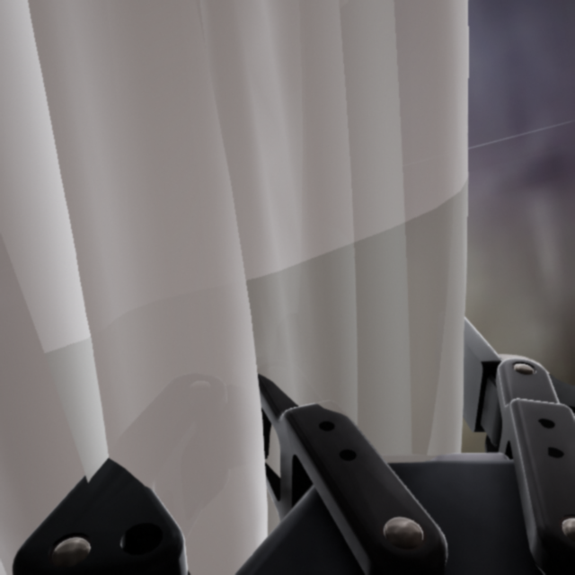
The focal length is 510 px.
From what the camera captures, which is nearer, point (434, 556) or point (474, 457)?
point (434, 556)

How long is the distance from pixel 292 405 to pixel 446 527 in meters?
0.04

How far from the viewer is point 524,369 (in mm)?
125

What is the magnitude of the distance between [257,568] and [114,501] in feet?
0.09

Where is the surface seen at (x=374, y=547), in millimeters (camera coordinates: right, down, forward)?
(12, 36, 70)

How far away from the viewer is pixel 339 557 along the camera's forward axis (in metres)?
0.08

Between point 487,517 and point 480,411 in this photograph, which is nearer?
point 487,517

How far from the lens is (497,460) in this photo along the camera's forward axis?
9.8 cm

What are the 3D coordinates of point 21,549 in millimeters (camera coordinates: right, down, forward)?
(-39, 39, 75)

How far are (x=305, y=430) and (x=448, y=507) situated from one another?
0.03 m

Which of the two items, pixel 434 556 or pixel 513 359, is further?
pixel 513 359

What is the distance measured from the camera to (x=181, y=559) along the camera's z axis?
0.08m

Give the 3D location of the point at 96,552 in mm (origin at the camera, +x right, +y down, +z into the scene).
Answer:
(-28, 39, 74)

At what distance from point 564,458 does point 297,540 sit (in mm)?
48

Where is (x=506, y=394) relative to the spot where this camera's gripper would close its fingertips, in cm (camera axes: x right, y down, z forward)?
(2.3, 0.8, -5.8)

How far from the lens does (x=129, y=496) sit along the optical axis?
0.09 metres

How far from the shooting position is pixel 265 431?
12.1cm

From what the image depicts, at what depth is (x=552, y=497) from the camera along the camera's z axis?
80mm

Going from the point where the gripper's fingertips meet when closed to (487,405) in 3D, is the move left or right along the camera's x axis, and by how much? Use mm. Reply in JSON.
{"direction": "right", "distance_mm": 27}

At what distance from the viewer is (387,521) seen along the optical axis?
74mm

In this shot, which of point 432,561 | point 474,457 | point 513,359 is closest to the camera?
point 432,561

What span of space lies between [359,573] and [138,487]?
0.04 meters

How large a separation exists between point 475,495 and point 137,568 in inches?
2.24

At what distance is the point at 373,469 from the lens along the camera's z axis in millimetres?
85

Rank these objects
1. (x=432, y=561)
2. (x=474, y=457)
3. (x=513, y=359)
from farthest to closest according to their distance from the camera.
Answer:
(x=513, y=359) → (x=474, y=457) → (x=432, y=561)

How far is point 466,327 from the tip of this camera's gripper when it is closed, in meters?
0.03
